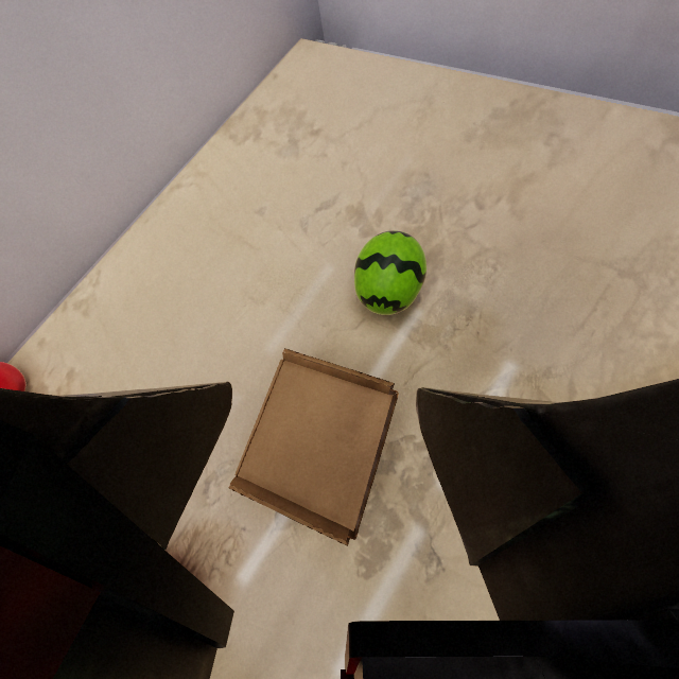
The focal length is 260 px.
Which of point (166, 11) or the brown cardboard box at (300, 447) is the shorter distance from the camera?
the brown cardboard box at (300, 447)
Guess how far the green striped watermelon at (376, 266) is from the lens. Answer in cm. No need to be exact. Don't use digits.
twenty-three centimetres
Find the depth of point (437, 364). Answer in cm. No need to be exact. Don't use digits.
twenty-six centimetres
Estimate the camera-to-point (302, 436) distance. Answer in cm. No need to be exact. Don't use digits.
twenty centimetres
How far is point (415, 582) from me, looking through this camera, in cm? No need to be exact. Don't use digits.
twenty-one centimetres
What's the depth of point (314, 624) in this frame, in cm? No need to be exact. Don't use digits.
twenty-two centimetres
